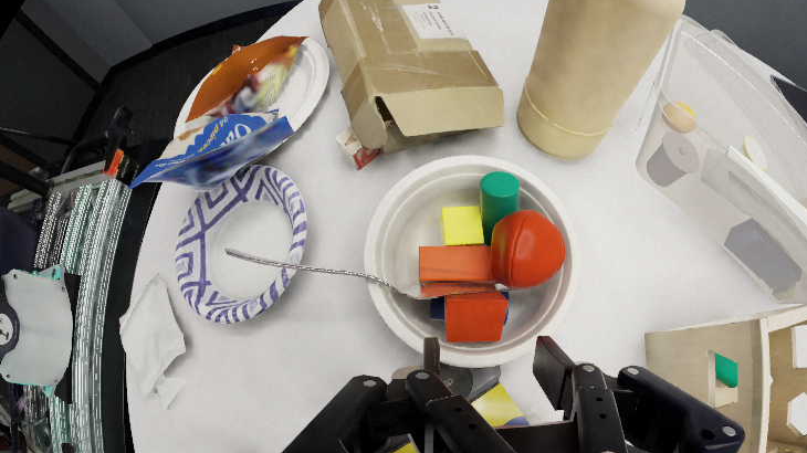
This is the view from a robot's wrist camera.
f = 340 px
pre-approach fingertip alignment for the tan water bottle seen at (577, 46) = Right: 7.3 centimeters, up: 18.8 centimeters.
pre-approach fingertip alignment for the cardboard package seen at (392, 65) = Left: 5.9 centimeters, up: 19.9 centimeters.
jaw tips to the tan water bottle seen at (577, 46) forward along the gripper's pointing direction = 5.1 centimeters.
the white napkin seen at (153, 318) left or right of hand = Left.
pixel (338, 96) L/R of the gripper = Left.
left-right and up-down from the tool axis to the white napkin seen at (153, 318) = Left: 33.2 centimeters, down: 3.4 centimeters.
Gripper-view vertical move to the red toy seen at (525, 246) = Up.
